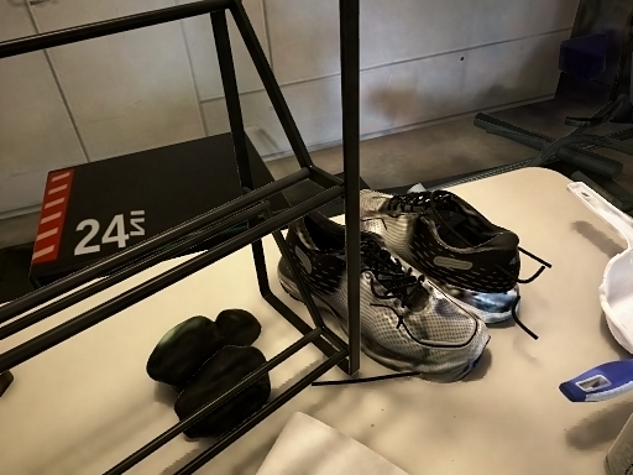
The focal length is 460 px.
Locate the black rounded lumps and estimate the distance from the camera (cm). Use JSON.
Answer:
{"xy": [205, 334], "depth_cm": 51.0}

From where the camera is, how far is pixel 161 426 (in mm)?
479

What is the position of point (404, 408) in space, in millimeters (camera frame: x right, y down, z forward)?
(91, 176, 478)

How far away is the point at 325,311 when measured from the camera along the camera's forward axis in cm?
58.3

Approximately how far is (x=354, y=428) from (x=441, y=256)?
0.726ft

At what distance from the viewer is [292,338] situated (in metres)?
0.561

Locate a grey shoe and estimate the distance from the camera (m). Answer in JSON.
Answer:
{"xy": [432, 332], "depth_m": 0.490}

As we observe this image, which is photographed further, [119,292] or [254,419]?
[119,292]

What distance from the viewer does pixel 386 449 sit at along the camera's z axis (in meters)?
0.445

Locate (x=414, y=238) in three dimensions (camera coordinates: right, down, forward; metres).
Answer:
(0.125, 0.001, 0.591)

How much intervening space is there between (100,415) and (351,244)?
1.090ft

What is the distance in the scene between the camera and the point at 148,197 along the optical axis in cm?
152.2

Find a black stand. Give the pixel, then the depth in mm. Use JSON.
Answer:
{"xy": [351, 173], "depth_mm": 355}

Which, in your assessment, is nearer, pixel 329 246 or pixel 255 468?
pixel 255 468

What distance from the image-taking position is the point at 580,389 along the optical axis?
403 mm

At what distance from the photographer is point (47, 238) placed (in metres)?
1.379

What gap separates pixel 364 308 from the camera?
513 millimetres

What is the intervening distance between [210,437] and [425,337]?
241 mm

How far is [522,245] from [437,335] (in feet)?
0.874
